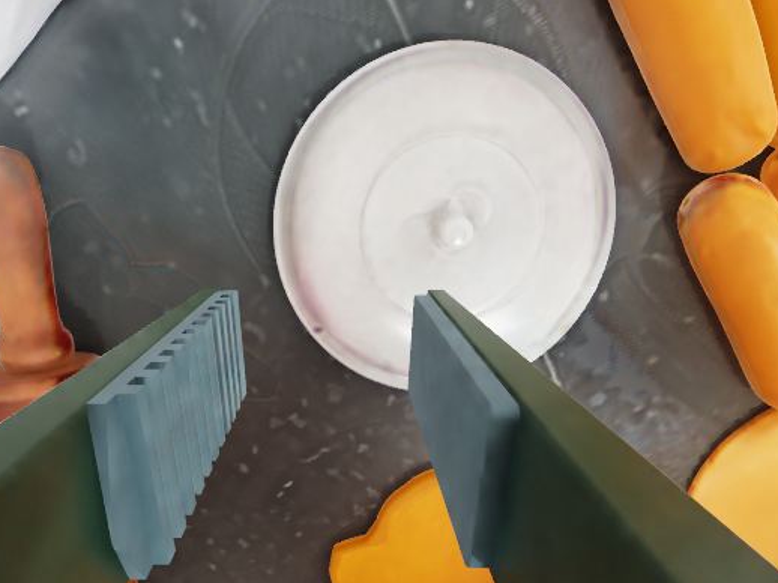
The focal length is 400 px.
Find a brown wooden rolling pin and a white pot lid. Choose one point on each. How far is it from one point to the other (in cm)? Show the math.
Brown wooden rolling pin: at (6, 260), depth ≈ 16.4 cm
White pot lid: at (520, 170), depth ≈ 16.6 cm
Gap across the image ≈ 21.5 cm
Depth gap = 16.6 − 16.4 = 0.2 cm
Straight-line distance = √(gap across the image² + depth gap²) = √(21.5² + 0.2²) = 21.5 cm
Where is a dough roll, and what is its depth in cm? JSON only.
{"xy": [750, 241], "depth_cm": 16.7}
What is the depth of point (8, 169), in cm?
15.9
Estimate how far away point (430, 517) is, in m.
0.225
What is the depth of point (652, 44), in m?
0.156
